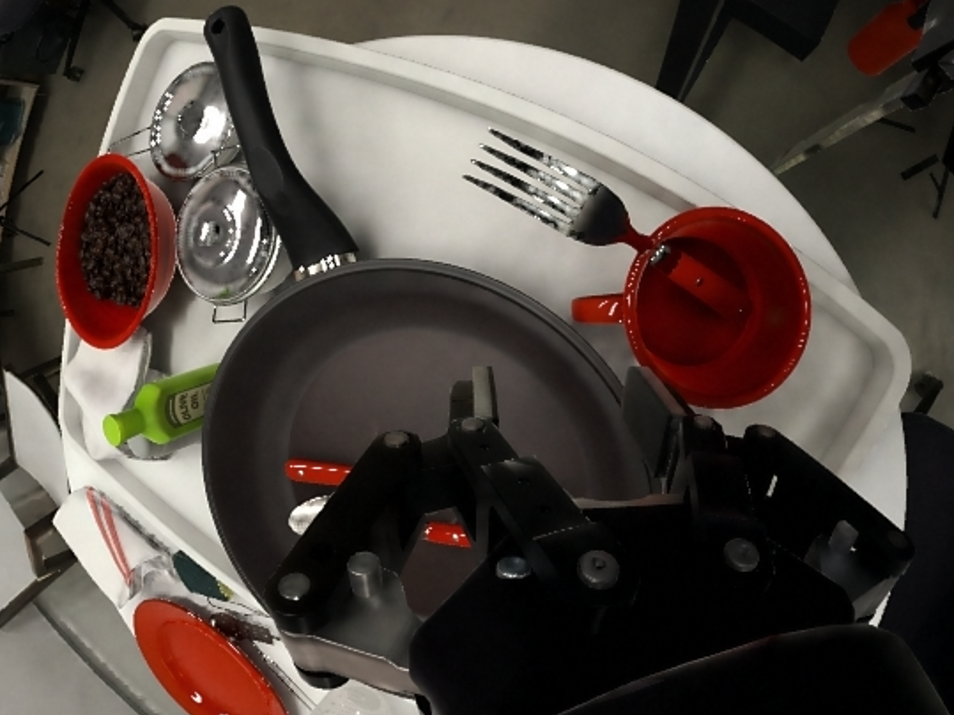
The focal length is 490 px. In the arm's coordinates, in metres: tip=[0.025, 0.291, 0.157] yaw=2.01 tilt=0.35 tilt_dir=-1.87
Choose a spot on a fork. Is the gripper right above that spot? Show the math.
Fork: pixel (609, 216)
Spot straight below the gripper: (569, 352)
Error right in the image ≈ 0.017 m
Error up in the image ≈ 0.063 m
Image right, in the arm's axes = (cos(yaw), sin(yaw)) = (cos(2.01), sin(2.01)) = (-0.425, 0.905)
Image up, in the arm's axes = (-sin(yaw), cos(yaw)) = (-0.905, -0.425)
Move = error right × image right + error up × image up = 0.017 × (-0.425, 0.905) + 0.063 × (-0.905, -0.425) = (-0.064, -0.011) m
Target = tip + move = (0.025, 0.291) + (-0.064, -0.011) = (-0.039, 0.280) m
Length of the move = √((-0.064)² + (-0.011)²) = 0.065 m
Lined up (within 0.02 m)? 0.065 ≥ 0.02, so no
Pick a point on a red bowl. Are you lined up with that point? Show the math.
Red bowl: pixel (98, 324)
Spot straight below the gripper: (569, 352)
Error right in the image ≈ -0.392 m
Error up in the image ≈ 0.022 m
Image right, in the arm's axes = (cos(yaw), sin(yaw)) = (cos(2.01), sin(2.01)) = (-0.425, 0.905)
Image up, in the arm's axes = (-sin(yaw), cos(yaw)) = (-0.905, -0.425)
Move = error right × image right + error up × image up = -0.392 × (-0.425, 0.905) + 0.022 × (-0.905, -0.425) = (0.147, -0.364) m
Target = tip + move = (0.025, 0.291) + (0.147, -0.364) = (0.172, -0.073) m
Length of the move = √(0.147² + (-0.364)²) = 0.393 m
Lined up (within 0.02 m)? 0.393 ≥ 0.02, so no
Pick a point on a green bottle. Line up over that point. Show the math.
Green bottle: pixel (177, 416)
Spot straight below the gripper: (569, 352)
Error right in the image ≈ -0.258 m
Error up in the image ≈ -0.046 m
Image right, in the arm's axes = (cos(yaw), sin(yaw)) = (cos(2.01), sin(2.01)) = (-0.425, 0.905)
Image up, in the arm's axes = (-sin(yaw), cos(yaw)) = (-0.905, -0.425)
Move = error right × image right + error up × image up = -0.258 × (-0.425, 0.905) + (-0.046) × (-0.905, -0.425) = (0.151, -0.214) m
Target = tip + move = (0.025, 0.291) + (0.151, -0.214) = (0.176, 0.077) m
Length of the move = √(0.151² + (-0.214)²) = 0.262 m
Already lined up (within 0.02 m)? 0.262 ≥ 0.02, so no
